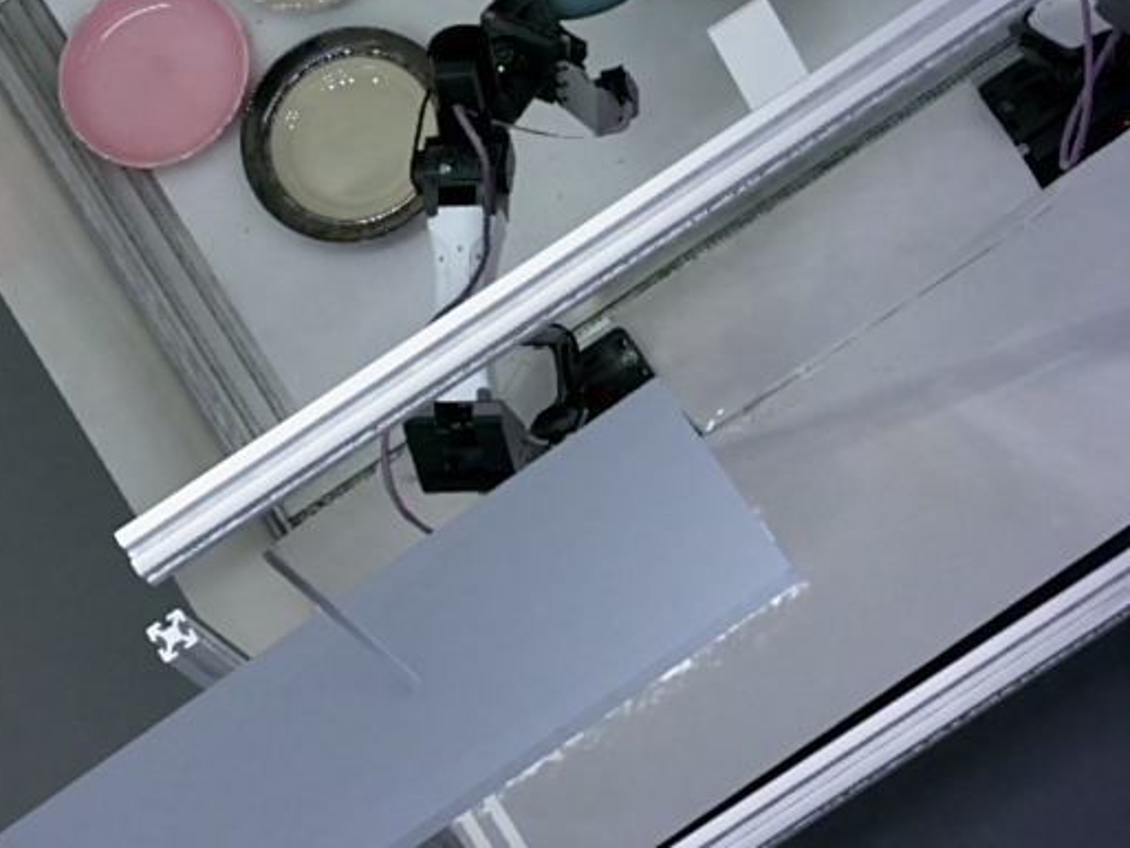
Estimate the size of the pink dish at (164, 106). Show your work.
True size ~ 20.1 cm
Edge pixels: (82, 143), (223, 2)
Size in pixels = sqrt((223 - 82)**2 + (143 - 2)**2) = 199 px
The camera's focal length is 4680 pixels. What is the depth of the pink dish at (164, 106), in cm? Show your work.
Distance from the camera = focal length * true size / size in pixels = 4680 * 20.1 / 199 = 472.7 cm
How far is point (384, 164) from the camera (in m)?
4.641
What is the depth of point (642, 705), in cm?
440.7
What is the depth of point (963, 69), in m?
4.540
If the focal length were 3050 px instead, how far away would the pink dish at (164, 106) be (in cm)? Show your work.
Distance from the camera = focal length * true size / size in pixels = 3050 * 20.1 / 199 = 308.1 cm
